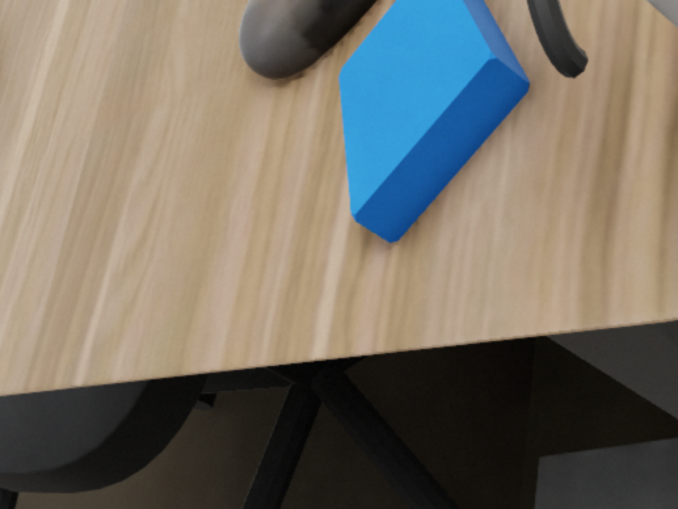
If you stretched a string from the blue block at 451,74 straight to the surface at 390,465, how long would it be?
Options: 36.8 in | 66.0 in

36.8 in

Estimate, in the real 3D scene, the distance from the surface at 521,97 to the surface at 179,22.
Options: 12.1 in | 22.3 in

12.1 in

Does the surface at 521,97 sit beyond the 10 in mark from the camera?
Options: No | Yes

Yes

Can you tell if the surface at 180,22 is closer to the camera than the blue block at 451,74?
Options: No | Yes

No

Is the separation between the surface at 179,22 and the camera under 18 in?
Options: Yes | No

No

